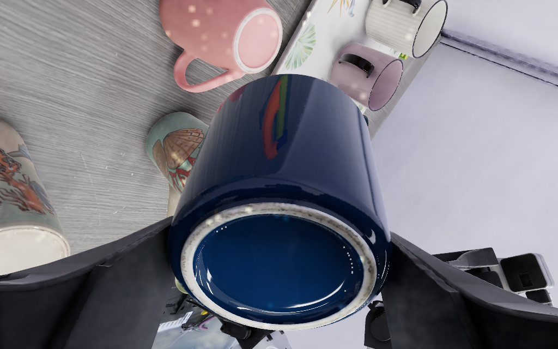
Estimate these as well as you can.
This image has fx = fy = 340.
**How far back from the lens is the spot at pixel (42, 68)? Reply in plain English.**
From where the picture was taken, the spot at pixel (42, 68) is about 29.1 cm away.

**Which would the camera see as farther away: the dark blue mug at (265, 227) or the spot at pixel (417, 129)? Reply in plain English.**
Of the dark blue mug at (265, 227) and the spot at pixel (417, 129), the more remote from the camera is the spot at pixel (417, 129).

**Estimate depth: the pale pink mug at (374, 73). Reply in plain English.**
By my estimate, the pale pink mug at (374, 73) is 51.9 cm from the camera.

**I want the one farther from the camera, the spot at pixel (240, 92) or the spot at pixel (387, 212). Reply in plain English.**
Of the pair the spot at pixel (240, 92) and the spot at pixel (387, 212), the one farther out is the spot at pixel (387, 212).

**Quick one: the spot at pixel (124, 289) or the spot at pixel (465, 220), which is farther out from the camera? Reply in plain English.**
Between the spot at pixel (465, 220) and the spot at pixel (124, 289), the one lying at greater depth is the spot at pixel (465, 220).

**Camera-to-spot at pixel (147, 13) range? Reply in plain English.**
The image puts the spot at pixel (147, 13) at a depth of 32.6 cm.

